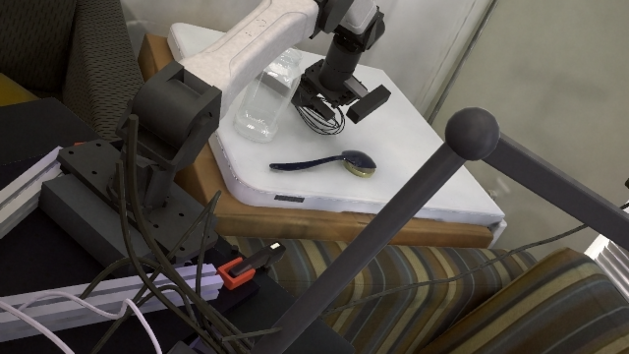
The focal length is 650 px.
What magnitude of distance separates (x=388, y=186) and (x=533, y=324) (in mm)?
354

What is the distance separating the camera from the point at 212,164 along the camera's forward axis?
1128 mm

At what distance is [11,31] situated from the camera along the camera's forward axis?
4.372ft

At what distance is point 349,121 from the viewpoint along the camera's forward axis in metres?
1.408

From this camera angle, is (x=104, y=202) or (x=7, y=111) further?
(x=7, y=111)

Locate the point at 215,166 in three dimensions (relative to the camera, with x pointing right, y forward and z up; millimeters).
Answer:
(-171, 1126, 18)

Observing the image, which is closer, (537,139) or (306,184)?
(306,184)

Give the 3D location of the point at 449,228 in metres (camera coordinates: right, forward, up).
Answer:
(0.265, 1.274, -0.101)

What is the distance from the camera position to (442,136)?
2.119 metres

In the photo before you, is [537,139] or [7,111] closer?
[7,111]

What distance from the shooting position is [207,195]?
105.4 centimetres

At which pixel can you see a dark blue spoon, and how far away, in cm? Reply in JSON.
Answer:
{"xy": [357, 156], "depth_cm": 121.7}

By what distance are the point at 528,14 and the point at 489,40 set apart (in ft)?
0.494

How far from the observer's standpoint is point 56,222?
2.311 ft

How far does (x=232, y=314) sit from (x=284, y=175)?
1.402 feet

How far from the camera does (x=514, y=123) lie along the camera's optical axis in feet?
6.120

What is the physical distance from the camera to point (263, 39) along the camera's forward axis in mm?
746

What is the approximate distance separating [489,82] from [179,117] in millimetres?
1482
